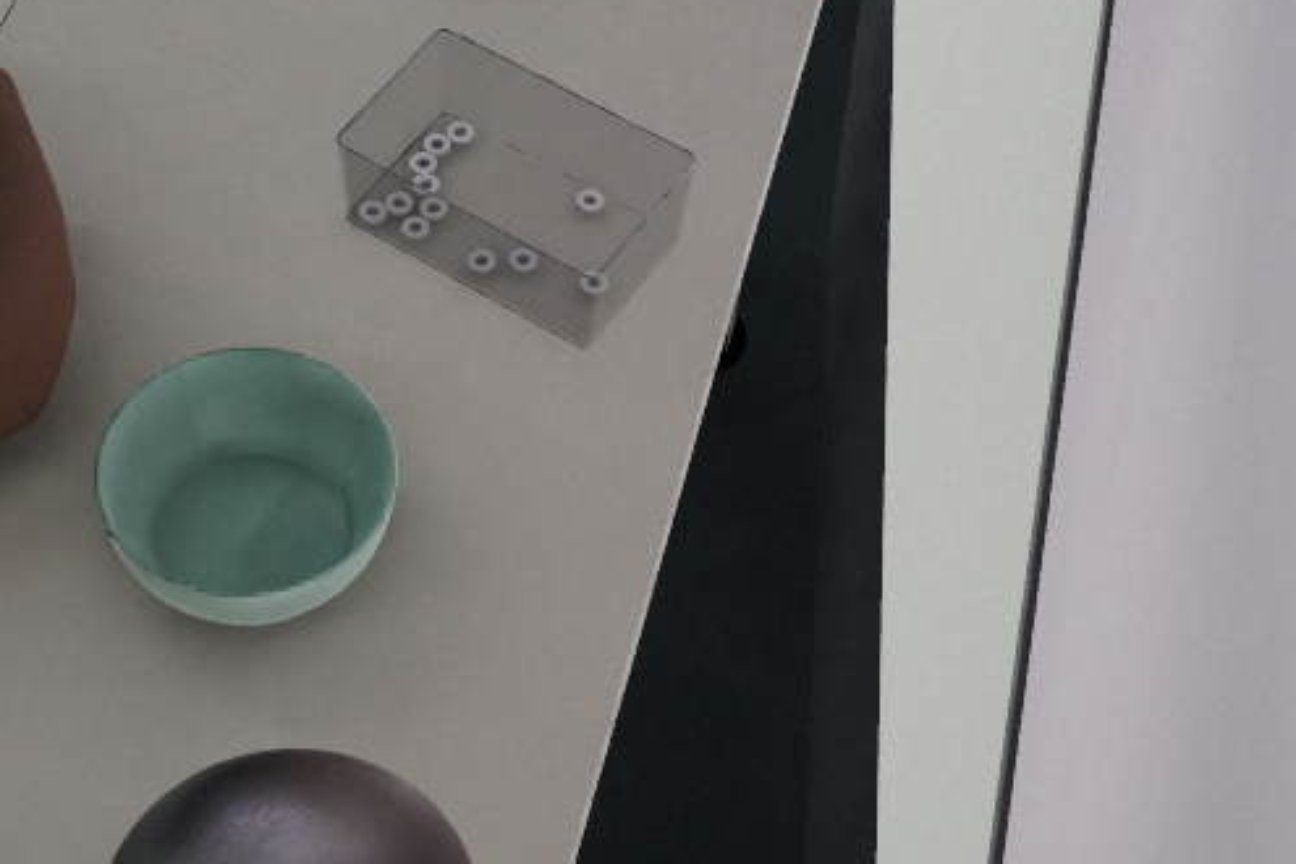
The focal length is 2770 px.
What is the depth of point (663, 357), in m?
1.291
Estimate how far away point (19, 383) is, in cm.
122.1
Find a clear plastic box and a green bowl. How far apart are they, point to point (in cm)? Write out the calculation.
Clear plastic box: pixel (514, 242), depth ≈ 126.2 cm
Green bowl: pixel (229, 538), depth ≈ 123.1 cm
Gap across the image ≈ 18.5 cm
Depth gap = 126.2 − 123.1 = 3.1 cm
Total distance = √(gap across the image² + depth gap²) = √(18.5² + 3.1²) = 18.8 cm
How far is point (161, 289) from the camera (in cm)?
132.3
